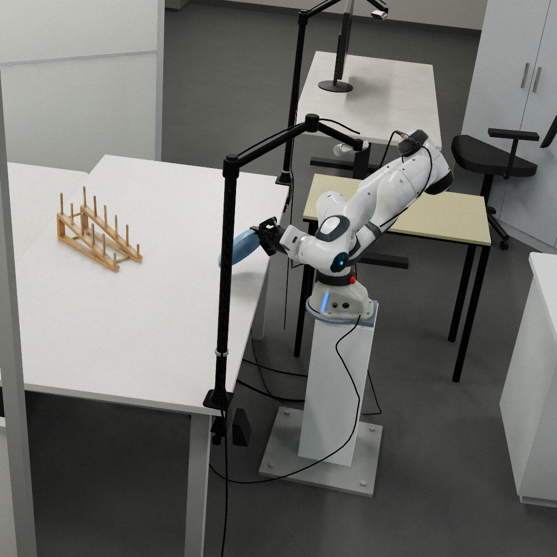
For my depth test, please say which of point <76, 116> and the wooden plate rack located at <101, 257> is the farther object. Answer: point <76, 116>
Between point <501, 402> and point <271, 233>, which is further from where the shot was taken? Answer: point <501, 402>
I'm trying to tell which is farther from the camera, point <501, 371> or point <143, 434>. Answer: point <501, 371>
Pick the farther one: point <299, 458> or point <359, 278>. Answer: point <359, 278>
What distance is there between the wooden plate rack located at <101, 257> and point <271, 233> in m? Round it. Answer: 0.6
